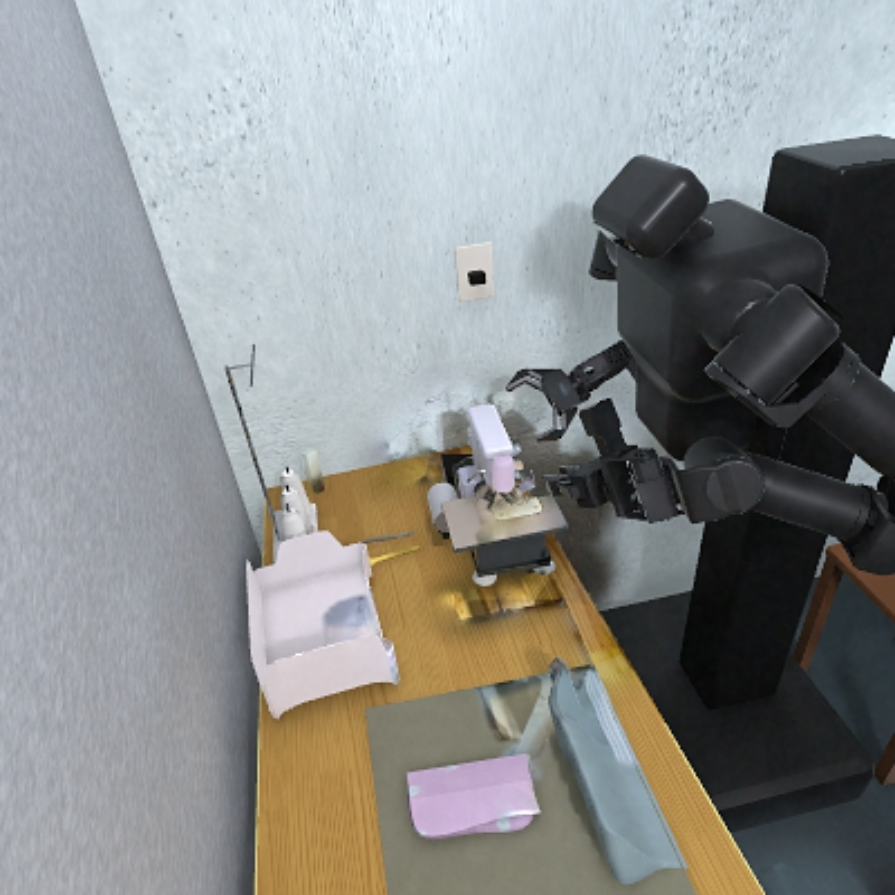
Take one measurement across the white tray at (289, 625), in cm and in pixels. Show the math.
True size ≈ 20.8 cm
Edges: (250, 637), (373, 603)
Size in the image = sqrt((373 - 250)^2 + (637 - 603)^2) = 128 px
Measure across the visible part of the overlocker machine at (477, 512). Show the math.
True size ≈ 20.0 cm
Edges: (443, 535), (532, 475)
Size in the image = sqrt((532 - 443)^2 + (535 - 475)^2) = 107 px
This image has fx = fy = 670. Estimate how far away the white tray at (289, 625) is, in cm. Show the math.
Depth = focal length * true size / size in the image = 670 * 20.8 / 128 = 108.9 cm
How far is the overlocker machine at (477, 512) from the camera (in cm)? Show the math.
Depth = focal length * true size / size in the image = 670 * 20.0 / 107 = 125.2 cm
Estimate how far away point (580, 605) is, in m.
1.112
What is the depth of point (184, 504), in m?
1.007
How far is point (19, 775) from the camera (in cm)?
47.0
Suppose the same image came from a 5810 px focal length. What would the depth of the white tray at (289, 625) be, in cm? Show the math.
Depth = focal length * true size / size in the image = 5810 * 20.8 / 128 = 944.1 cm
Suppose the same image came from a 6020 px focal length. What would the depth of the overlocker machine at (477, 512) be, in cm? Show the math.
Depth = focal length * true size / size in the image = 6020 * 20.0 / 107 = 1125.2 cm
